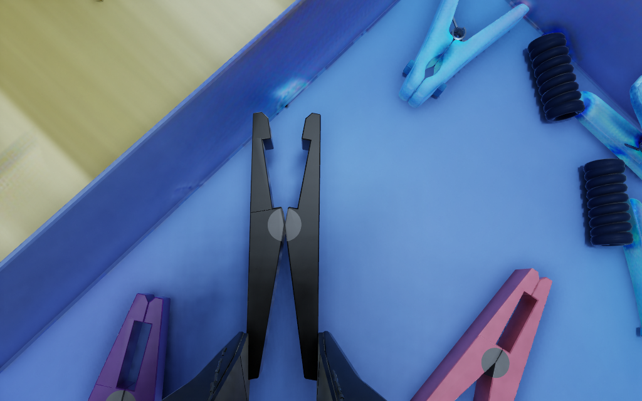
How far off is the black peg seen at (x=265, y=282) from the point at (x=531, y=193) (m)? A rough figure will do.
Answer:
0.10 m.
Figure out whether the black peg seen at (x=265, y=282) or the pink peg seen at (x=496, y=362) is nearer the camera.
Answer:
The black peg.
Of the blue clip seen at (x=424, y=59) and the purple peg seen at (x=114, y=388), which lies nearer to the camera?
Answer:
The purple peg.
